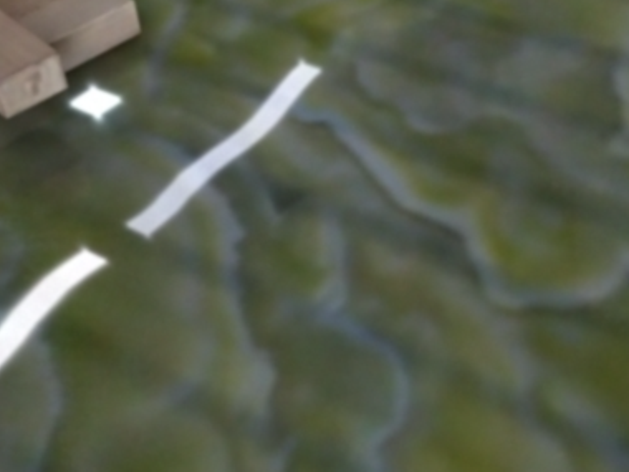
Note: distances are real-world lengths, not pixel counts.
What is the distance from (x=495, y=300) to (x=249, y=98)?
0.430ft

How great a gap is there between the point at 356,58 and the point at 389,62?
13mm

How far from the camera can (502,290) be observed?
36.3 centimetres

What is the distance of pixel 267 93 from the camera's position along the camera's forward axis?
444 millimetres

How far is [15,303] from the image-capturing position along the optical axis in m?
0.378

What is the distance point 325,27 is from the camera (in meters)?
0.471

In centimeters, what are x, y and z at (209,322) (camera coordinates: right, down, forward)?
(-3.0, 2.5, 36.5)

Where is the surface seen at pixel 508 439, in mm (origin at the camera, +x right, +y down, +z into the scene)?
(51, 53, 324)

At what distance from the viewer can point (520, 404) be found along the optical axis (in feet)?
1.089

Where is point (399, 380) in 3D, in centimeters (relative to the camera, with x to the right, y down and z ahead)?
(2.3, 3.9, 34.2)

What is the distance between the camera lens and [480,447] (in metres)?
0.323

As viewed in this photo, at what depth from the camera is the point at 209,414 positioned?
0.340m

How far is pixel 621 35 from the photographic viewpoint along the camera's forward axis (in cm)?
45.1

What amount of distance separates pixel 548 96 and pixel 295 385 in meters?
0.150

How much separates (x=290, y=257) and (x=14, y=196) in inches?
3.88

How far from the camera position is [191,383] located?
349 mm
